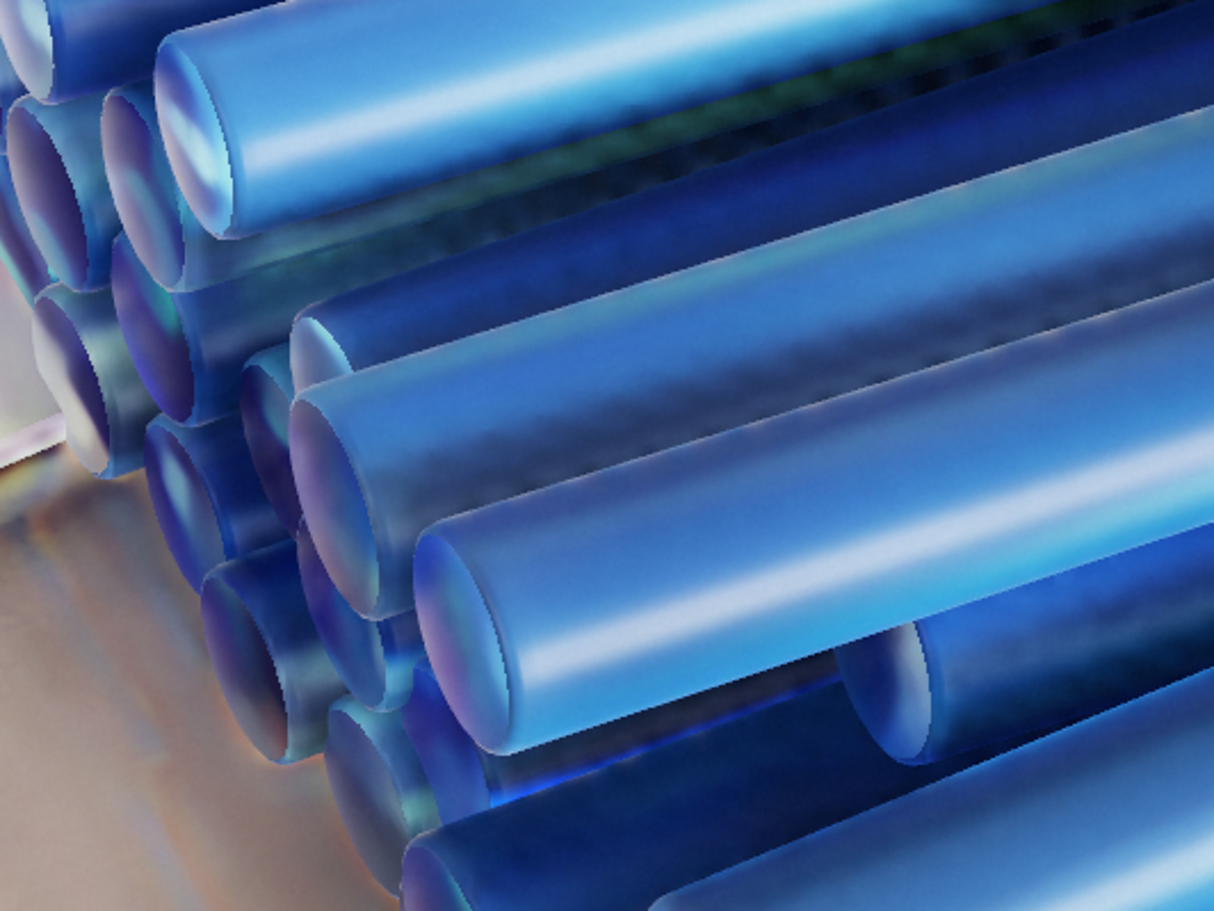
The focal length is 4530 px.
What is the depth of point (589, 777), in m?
0.46
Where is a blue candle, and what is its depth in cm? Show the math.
Position in the image: (1009, 430)
Endpoints: (801, 408), (874, 632)
Span in the image = √((874 - 801)² + (632 - 408)²) = 236 px
Actual span ≈ 2.2 cm
Depth = focal length · actual span / span in the image = 4530 · 2.2 / 236 = 42.2 cm
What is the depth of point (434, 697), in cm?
47.1
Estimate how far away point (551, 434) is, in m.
0.43
